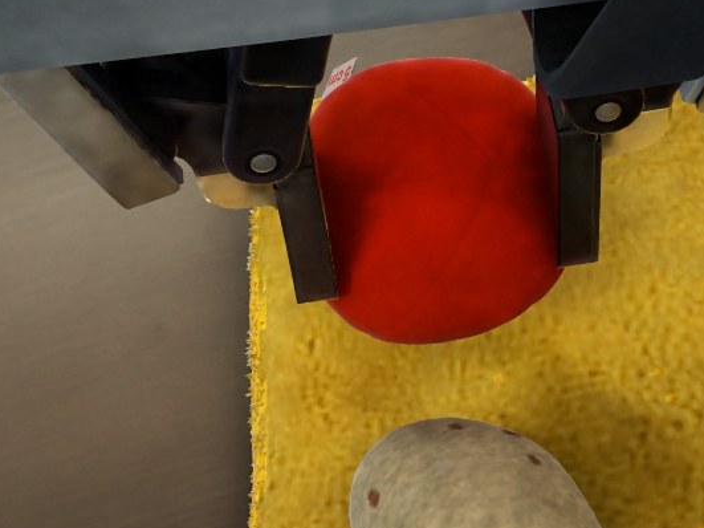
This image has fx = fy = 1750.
Query: Looking from the camera, how much further away is the surface at 240,368 than the surface at 597,97 (centimetres)? Format: JSON
Result: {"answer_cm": 12.1}
Query: How far does the surface at 666,116 lie from the point of view of this shot (centimetres)? Format: JSON
Result: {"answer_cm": 28.2}
Query: the surface at 679,73 or the surface at 276,84 nearer to camera
Format: JSON
Result: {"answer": "surface at 679,73"}
Query: Tell me how far into the scene the surface at 573,312 sits, measured from the camera. (Unit: centimetres) Format: JSON
Result: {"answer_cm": 35.3}
Query: Camera-to-surface at 581,147 range (centimetres)? Format: JSON
Result: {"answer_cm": 28.1}
Query: For the log: distance between the surface at 240,368 and the surface at 276,84 (centimetres)? Format: JSON
Result: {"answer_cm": 14.5}
